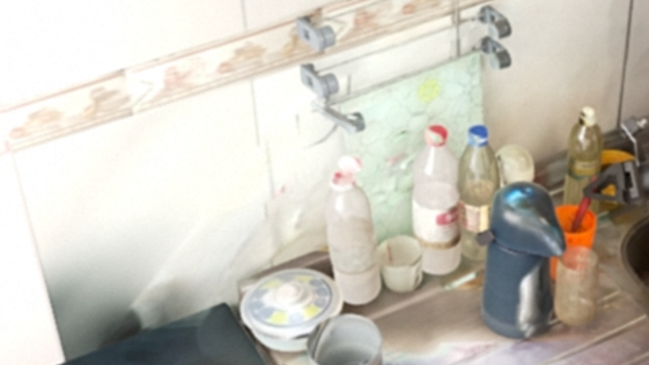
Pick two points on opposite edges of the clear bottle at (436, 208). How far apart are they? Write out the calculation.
Physical span ≈ 7.7 cm
Opposite edges: (412, 208), (459, 208)
Span in pixels = 459 - 412 = 47 px
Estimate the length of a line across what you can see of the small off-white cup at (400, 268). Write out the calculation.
Physical span ≈ 9.5 cm
Opposite edges: (400, 235), (400, 292)
Span in pixels = 292 - 235 = 57 px
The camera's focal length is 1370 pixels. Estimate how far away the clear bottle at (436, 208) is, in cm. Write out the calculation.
Depth = focal length × physical span / span in pixels = 1370 × 7.7 / 47 = 224.4 cm
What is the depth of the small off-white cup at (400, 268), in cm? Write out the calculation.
Depth = focal length × physical span / span in pixels = 1370 × 9.5 / 57 = 228.3 cm
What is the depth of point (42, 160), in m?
1.905
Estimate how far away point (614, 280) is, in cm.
232.5
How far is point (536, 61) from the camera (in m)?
2.316
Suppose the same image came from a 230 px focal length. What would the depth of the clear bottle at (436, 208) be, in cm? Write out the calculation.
Depth = focal length × physical span / span in pixels = 230 × 7.7 / 47 = 37.7 cm
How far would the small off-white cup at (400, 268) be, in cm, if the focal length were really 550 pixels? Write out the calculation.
Depth = focal length × physical span / span in pixels = 550 × 9.5 / 57 = 91.7 cm
